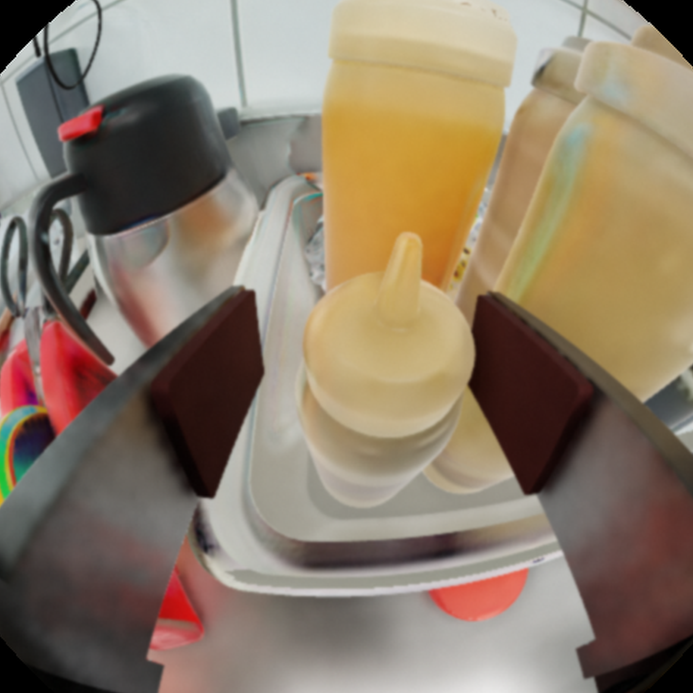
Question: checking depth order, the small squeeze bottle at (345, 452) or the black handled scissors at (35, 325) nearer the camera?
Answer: Comparing the small squeeze bottle at (345, 452) and the black handled scissors at (35, 325), the smaller distance from the camera belongs to the small squeeze bottle.

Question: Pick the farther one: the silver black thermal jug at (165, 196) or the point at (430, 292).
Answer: Of the silver black thermal jug at (165, 196) and the point at (430, 292), the more distant from the viewpoint is the silver black thermal jug at (165, 196).

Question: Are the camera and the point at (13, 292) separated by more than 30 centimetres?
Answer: no

